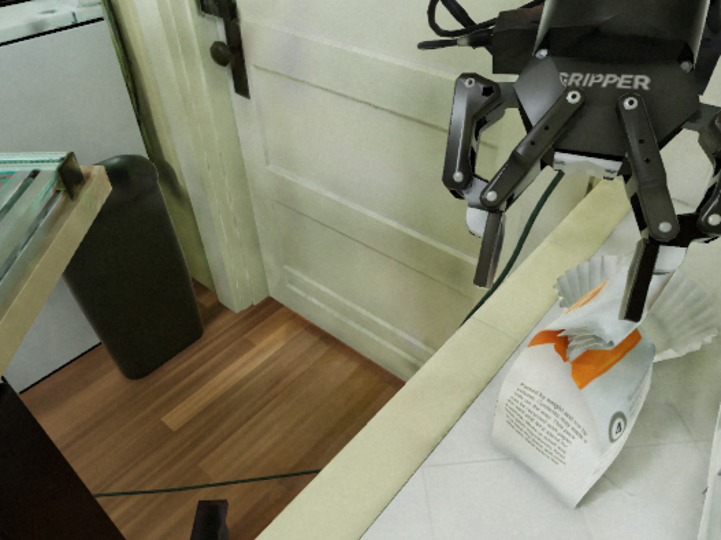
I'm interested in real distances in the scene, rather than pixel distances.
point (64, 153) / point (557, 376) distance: 20.4 inches.
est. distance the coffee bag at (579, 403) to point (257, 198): 53.5 inches.
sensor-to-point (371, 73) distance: 41.8 inches.
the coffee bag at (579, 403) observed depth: 13.1 inches.
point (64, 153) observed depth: 22.3 inches.
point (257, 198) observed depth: 62.5 inches.
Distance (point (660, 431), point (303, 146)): 42.8 inches.
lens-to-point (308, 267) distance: 63.9 inches.
